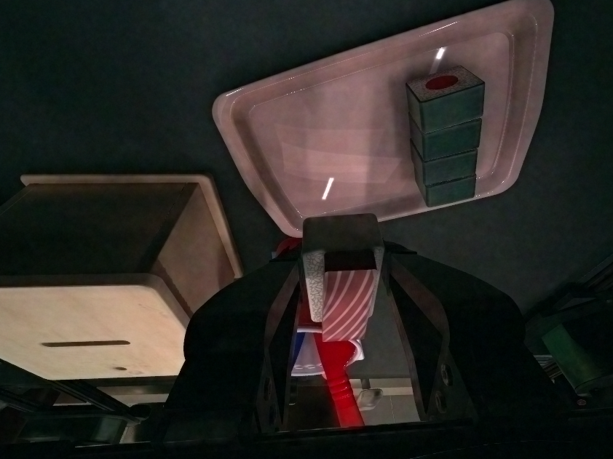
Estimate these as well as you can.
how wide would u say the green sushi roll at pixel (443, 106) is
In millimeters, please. 48 mm
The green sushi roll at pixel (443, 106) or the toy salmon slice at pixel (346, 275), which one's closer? the toy salmon slice
